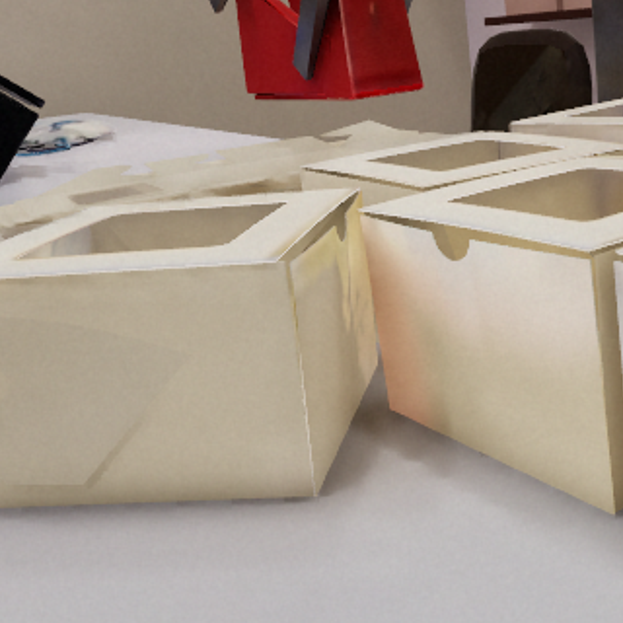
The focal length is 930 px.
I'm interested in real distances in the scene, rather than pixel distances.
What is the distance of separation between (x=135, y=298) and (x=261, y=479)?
3.04 inches

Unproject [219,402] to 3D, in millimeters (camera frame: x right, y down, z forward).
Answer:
(-31, 31, 335)

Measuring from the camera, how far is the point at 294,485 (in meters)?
0.34

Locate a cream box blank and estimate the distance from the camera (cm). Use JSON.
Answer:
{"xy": [289, 160], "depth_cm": 105.2}

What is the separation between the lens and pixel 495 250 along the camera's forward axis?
29.9 centimetres

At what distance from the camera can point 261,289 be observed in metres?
0.32

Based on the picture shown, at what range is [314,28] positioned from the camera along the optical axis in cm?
64.9

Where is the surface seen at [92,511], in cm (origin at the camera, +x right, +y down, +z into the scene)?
(-7.7, 7.1, 36.0)

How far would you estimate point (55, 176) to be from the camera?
135.7 centimetres

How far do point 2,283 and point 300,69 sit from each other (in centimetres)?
39.6

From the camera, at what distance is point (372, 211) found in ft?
1.21

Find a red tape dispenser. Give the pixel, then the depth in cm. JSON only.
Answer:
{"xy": [376, 43], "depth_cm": 64.8}

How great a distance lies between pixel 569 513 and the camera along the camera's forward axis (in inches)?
11.80

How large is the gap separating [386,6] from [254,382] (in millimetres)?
407

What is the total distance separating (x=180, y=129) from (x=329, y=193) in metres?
1.51

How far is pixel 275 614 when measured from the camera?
27.8 cm
